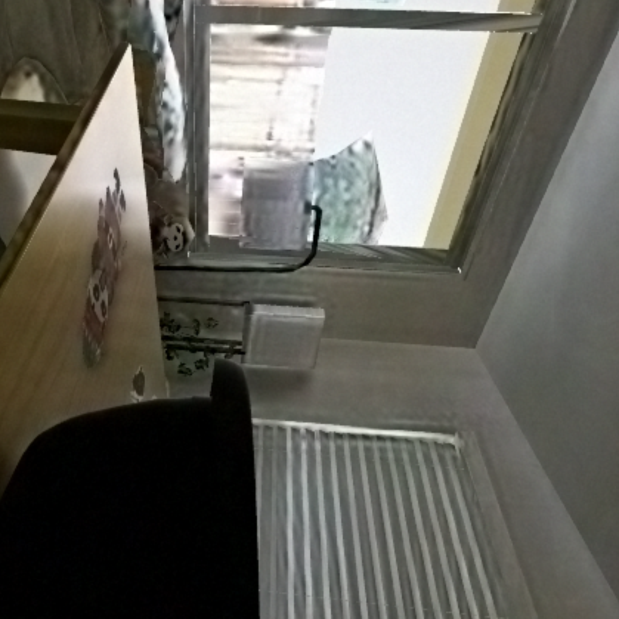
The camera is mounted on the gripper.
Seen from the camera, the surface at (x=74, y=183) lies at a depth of 13.0 inches.
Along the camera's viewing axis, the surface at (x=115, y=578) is 7.1 inches out.
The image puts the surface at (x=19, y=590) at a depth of 7.1 inches.
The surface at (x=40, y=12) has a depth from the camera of 49.5 inches.
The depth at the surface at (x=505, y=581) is 67.8 inches.
